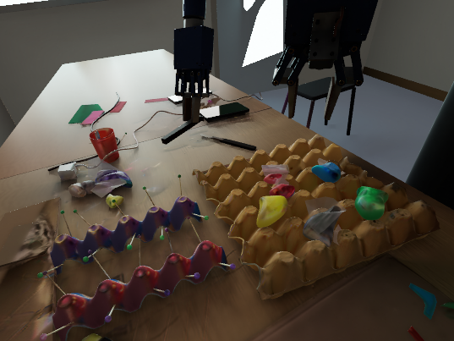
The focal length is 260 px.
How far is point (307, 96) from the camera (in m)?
1.694
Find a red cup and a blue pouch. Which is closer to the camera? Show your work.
Red cup: at (106, 142), depth ≈ 62.5 cm
Blue pouch: at (327, 173), depth ≈ 45.7 cm
Compare the depths: 45.7 < 62.5
Answer: blue pouch
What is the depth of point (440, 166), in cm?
56.1
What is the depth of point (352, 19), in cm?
26.0
